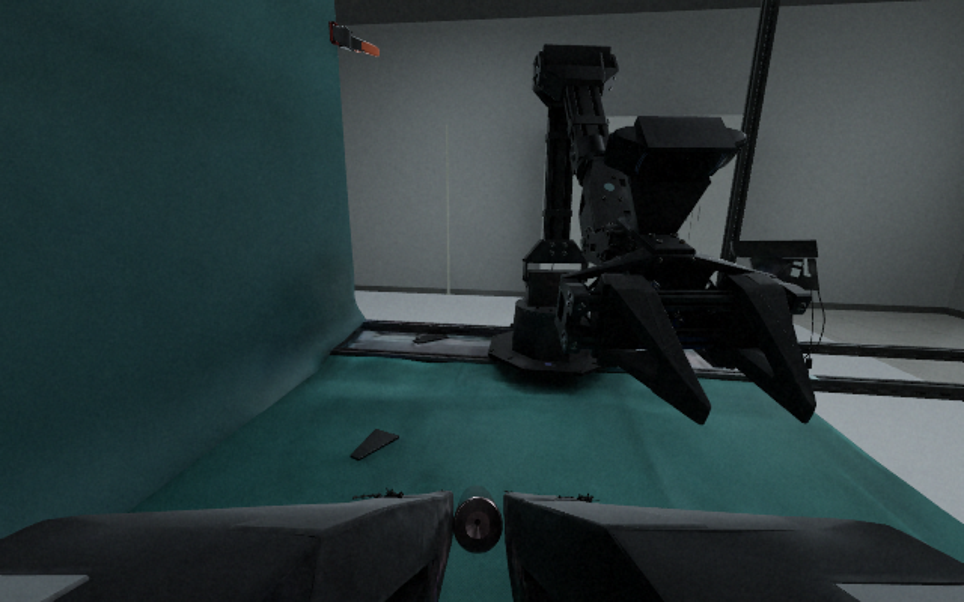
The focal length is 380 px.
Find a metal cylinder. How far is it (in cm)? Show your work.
Position in the image: (476, 532)
Edges: (453, 519), (501, 519)
Size in the image = 501 − 453 = 48 px
Real size ≈ 1.1 cm
Depth = focal length × real size ÷ size in the image = 380 × 1.1 ÷ 48 = 8.7 cm
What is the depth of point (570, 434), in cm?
45.5
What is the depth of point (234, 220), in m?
0.476
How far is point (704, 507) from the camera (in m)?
0.345
